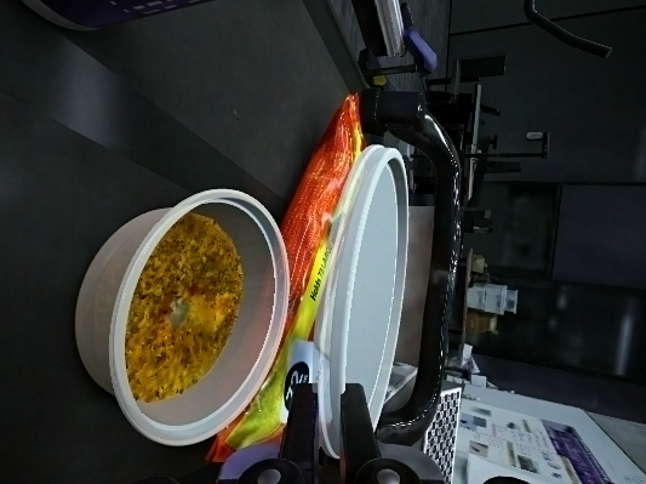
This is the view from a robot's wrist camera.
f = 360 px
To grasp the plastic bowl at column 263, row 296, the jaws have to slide left.
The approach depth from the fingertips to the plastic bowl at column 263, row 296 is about 12.2 cm.
